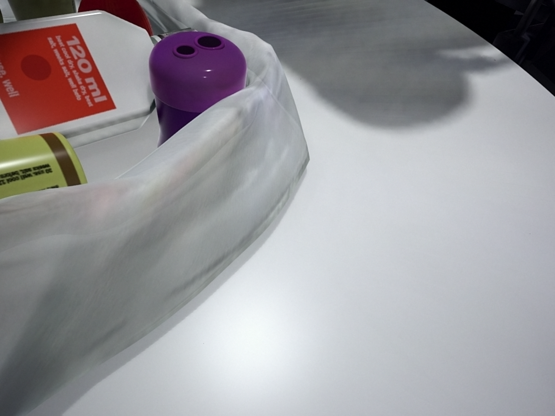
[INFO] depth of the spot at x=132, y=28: 8 inches
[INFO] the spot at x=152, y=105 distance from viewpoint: 8 inches
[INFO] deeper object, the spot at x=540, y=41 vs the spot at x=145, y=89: the spot at x=540, y=41
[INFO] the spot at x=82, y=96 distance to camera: 7 inches
